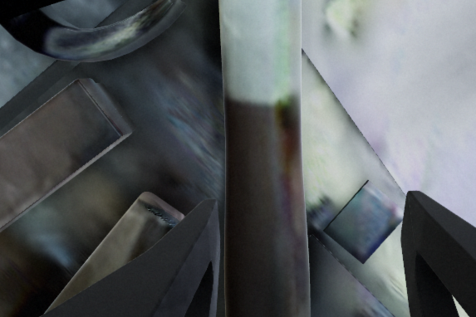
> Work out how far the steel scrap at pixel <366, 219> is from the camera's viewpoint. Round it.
22 cm
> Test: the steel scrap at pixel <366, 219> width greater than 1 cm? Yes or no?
yes
